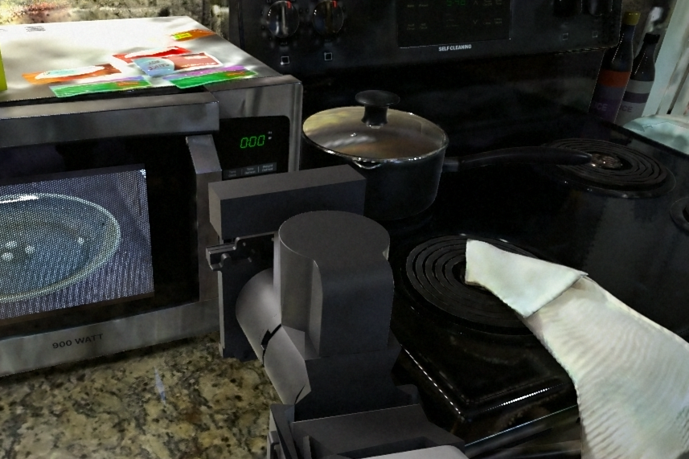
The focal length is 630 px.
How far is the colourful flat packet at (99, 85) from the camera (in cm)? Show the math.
Real size ≈ 8.7 cm
Endpoints: (54, 91), (147, 80)
Apparent size = sqrt((147 - 54)^2 + (91 - 80)^2) = 94 px
Depth = focal length * real size / apparent size = 630 * 8.7 / 94 = 58.3 cm
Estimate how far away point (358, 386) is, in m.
0.323
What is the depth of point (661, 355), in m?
0.628
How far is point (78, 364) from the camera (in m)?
0.690
